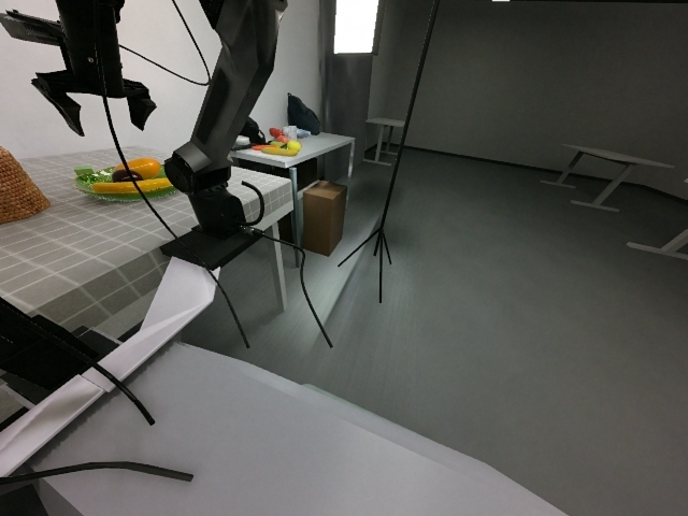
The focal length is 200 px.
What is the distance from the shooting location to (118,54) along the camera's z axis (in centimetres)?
33.2

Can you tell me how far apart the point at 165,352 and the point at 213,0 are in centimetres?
41.2

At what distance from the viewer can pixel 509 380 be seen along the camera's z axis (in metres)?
1.003

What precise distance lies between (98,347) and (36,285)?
0.576ft

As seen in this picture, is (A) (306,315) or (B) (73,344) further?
(A) (306,315)

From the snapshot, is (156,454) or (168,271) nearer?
(156,454)

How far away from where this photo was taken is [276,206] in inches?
29.29

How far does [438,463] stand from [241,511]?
205 mm

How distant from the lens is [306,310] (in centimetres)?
120.9

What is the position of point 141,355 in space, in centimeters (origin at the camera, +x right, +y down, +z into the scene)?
(-25.2, 12.1, 24.9)

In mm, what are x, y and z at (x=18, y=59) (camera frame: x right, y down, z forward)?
(-1010, -616, 623)

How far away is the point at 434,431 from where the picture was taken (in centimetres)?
81.3

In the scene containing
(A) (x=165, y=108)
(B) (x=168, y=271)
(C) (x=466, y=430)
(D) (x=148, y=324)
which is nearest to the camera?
(D) (x=148, y=324)

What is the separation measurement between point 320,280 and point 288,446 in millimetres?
1201

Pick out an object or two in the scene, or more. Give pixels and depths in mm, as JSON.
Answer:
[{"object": "rucksack", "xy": [297, 108], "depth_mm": 1728}]

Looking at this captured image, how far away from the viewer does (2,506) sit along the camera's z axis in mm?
580

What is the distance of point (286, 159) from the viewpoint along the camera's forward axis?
1.078 meters

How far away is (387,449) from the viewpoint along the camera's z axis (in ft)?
0.753
